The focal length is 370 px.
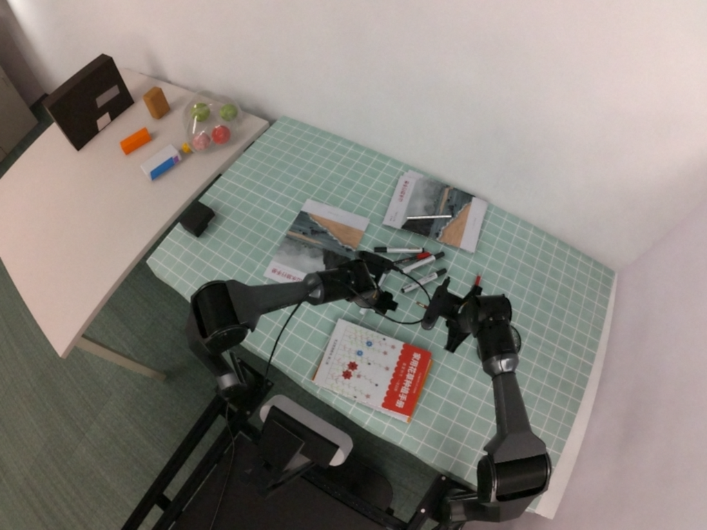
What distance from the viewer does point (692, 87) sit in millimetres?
460

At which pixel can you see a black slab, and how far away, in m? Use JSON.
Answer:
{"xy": [80, 120], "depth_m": 1.184}

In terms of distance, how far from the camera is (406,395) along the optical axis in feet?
2.711

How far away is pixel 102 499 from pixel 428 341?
1780 mm

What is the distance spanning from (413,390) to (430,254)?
39.0 centimetres

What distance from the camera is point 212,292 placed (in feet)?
1.747

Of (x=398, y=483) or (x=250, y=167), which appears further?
(x=398, y=483)

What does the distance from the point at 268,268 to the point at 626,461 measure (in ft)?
3.385

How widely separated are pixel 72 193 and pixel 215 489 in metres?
1.216

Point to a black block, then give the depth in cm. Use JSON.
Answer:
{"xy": [202, 216], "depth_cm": 104.2}

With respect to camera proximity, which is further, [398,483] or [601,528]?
[398,483]

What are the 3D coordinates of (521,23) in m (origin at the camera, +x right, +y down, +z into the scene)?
(0.358, -0.513, 0.606)

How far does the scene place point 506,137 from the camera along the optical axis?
2.899 feet

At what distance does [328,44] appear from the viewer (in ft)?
3.030

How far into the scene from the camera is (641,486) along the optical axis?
47.1 centimetres

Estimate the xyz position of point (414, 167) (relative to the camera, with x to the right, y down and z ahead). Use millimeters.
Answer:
(203, -325, 1182)

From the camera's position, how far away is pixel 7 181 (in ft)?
3.981

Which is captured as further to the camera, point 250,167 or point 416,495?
point 416,495

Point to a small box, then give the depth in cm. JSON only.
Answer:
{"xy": [161, 166], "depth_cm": 114.2}

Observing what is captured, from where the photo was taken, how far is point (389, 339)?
889 millimetres
